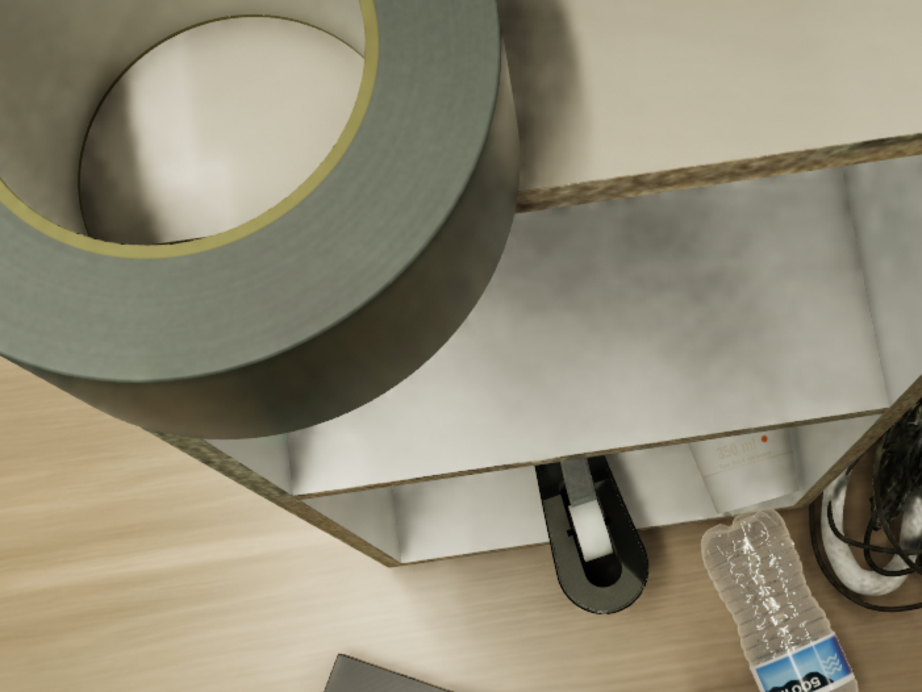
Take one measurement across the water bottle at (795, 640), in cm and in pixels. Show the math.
True size: about 6.0 cm
Opposite edges: (749, 662), (829, 626)
Size in the image = sqrt((829 - 749)^2 + (662 - 626)^2) = 88 px
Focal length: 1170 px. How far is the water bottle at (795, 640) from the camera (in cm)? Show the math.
Depth = focal length * true size / size in the image = 1170 * 6.0 / 88 = 79.8 cm
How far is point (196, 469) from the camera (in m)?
0.885
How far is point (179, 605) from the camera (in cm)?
86.6
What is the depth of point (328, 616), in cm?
86.3
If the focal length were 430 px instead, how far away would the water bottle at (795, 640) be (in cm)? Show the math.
Depth = focal length * true size / size in the image = 430 * 6.0 / 88 = 29.3 cm
